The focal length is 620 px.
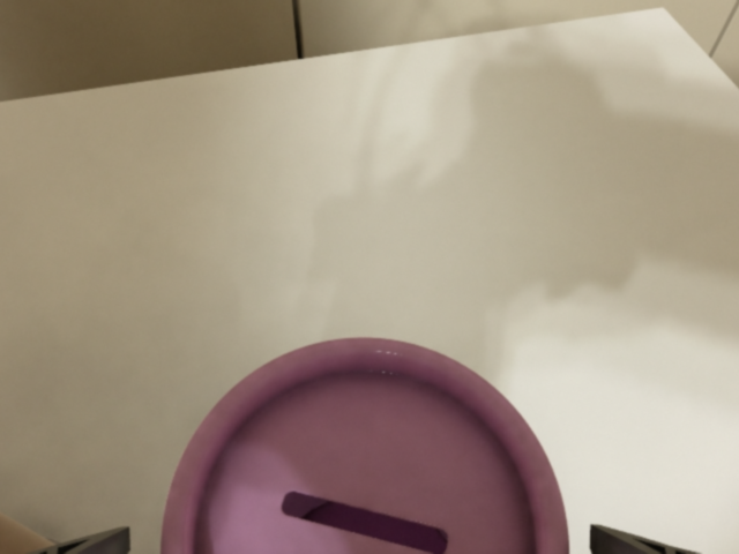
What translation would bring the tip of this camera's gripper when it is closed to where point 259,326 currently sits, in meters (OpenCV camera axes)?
(-0.045, -0.026, 0.149)

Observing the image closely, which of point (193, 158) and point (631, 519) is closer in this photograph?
point (631, 519)

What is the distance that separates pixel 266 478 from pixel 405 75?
0.288m

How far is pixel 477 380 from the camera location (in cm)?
12.6

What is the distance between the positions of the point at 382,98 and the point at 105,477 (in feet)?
0.778

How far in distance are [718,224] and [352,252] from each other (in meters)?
0.172

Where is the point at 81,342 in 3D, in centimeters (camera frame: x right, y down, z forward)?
(-12.0, 2.7, 25.4)

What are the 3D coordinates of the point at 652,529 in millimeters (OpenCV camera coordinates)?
(96, 86, 214)

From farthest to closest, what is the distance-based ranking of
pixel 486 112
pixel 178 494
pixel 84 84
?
pixel 84 84
pixel 486 112
pixel 178 494

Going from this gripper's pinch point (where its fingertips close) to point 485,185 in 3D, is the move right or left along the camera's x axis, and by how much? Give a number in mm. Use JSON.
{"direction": "right", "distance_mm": 59}

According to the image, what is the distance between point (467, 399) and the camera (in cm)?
12.9

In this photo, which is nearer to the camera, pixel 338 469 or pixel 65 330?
pixel 338 469

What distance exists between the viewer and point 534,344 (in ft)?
0.838

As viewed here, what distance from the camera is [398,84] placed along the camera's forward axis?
354mm

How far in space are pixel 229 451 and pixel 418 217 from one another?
0.190m

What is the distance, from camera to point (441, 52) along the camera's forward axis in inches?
14.66

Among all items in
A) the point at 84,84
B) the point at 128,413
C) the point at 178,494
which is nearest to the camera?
the point at 178,494

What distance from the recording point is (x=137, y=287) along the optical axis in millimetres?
270

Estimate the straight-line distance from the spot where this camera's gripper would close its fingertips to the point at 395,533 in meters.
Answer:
0.101

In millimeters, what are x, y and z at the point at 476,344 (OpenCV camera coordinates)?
(44, 28, 255)

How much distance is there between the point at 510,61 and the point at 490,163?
0.289 ft

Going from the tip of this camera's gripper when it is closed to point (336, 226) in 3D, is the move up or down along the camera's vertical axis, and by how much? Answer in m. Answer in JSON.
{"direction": "up", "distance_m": 0.070}

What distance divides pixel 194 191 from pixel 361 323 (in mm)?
113

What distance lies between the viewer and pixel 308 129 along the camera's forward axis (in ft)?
1.087

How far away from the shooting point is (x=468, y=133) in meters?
0.330

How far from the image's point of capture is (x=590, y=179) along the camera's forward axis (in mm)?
311
